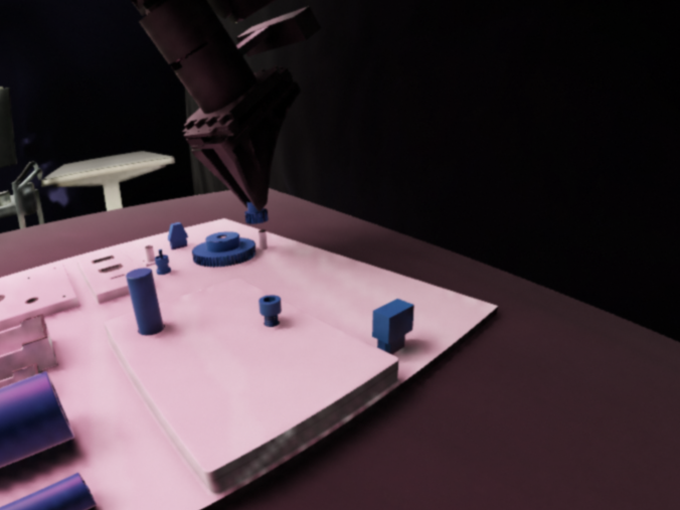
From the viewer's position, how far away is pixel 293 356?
19.0cm

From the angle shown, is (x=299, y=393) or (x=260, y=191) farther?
(x=260, y=191)

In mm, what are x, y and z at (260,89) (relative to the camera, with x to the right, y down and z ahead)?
(-66, -139, 308)

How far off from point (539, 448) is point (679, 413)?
0.092 metres

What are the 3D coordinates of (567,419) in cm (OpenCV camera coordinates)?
(11.1, 7.9, 15.9)

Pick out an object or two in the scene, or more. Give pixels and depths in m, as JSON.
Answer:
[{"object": "large blue gear", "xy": [216, 246], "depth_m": 0.355}, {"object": "table", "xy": [74, 175], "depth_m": 1.253}, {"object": "large blue cylinder", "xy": [33, 400], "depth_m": 0.121}]

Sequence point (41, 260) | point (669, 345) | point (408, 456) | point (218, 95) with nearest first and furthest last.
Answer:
point (408, 456)
point (669, 345)
point (218, 95)
point (41, 260)

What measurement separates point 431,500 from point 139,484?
0.112 metres

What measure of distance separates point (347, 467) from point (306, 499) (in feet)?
0.076

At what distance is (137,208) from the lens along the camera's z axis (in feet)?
2.145

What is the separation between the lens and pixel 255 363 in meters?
0.184

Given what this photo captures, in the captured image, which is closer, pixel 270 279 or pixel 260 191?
pixel 270 279

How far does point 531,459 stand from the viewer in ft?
0.461

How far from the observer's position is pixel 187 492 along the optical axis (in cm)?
12.3

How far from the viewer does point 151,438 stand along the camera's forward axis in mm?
148

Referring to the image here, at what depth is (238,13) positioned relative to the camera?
0.923 feet

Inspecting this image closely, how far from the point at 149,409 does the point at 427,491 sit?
130 millimetres

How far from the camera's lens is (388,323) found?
0.201 meters
